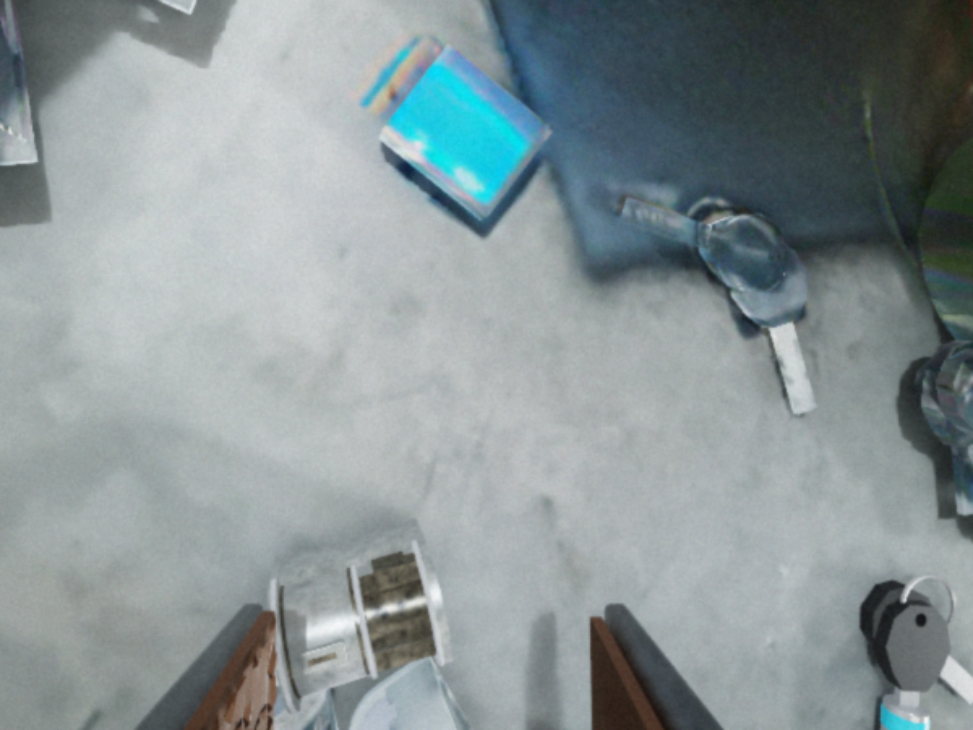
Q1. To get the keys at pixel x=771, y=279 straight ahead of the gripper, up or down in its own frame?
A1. It's up in the gripper's frame.

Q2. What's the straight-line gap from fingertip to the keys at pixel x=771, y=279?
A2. It's 13.9 centimetres.

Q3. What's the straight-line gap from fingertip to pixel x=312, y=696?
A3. It's 5.3 centimetres.

